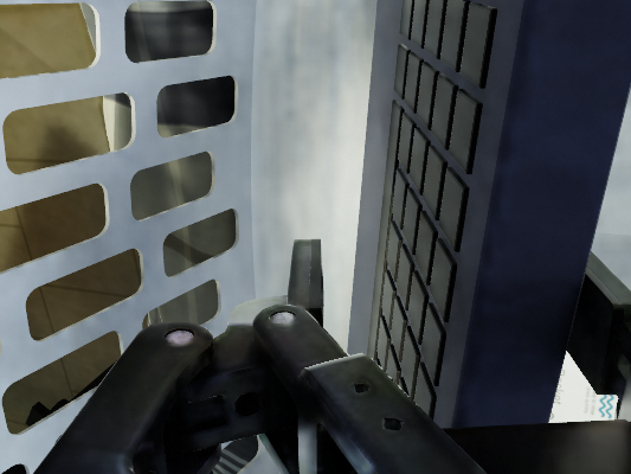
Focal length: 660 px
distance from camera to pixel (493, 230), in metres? 0.133 metres
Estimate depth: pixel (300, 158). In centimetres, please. 33.4 centimetres
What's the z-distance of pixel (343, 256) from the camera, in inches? 13.3 inches
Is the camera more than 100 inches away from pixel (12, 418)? No
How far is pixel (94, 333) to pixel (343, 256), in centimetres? 12.9 centimetres
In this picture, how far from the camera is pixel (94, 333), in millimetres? 271 millimetres
